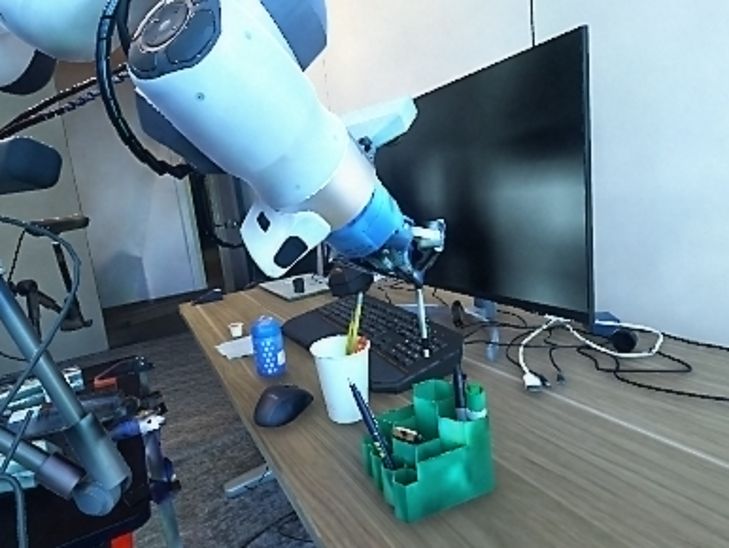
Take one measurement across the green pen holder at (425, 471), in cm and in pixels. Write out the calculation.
True size ≈ 12.1 cm
Edges: (411, 404), (452, 506)
Apparent size = √((452 − 411)² + (506 − 404)²) = 110 px
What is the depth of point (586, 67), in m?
0.581
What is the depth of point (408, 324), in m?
0.863
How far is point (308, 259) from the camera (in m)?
2.333
